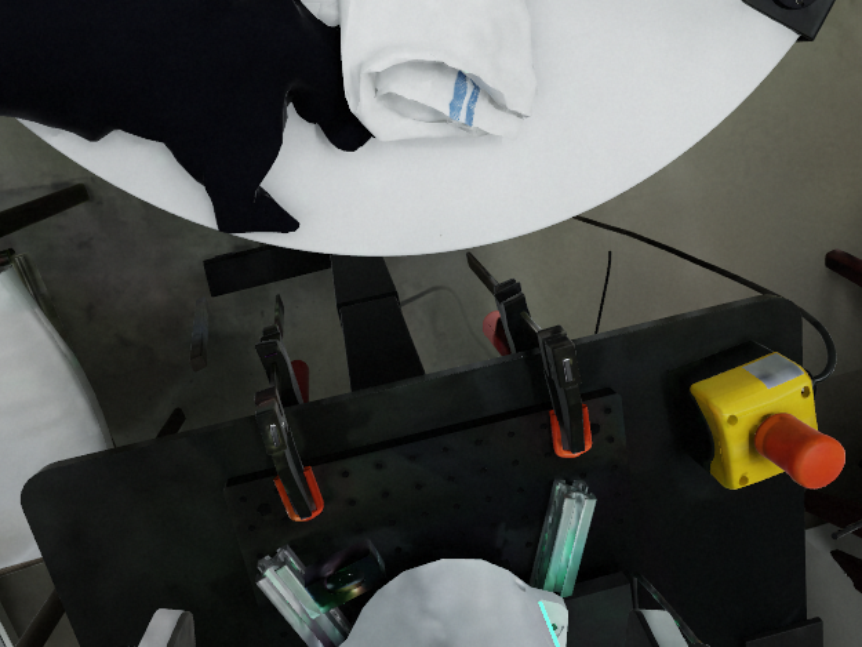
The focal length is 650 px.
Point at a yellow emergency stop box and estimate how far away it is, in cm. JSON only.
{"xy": [739, 396], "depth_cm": 45.2}
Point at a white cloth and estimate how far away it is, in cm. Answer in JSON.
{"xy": [436, 53], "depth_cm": 47.3}
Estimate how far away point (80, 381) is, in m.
0.905
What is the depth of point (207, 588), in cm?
50.3
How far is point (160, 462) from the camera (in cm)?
47.1
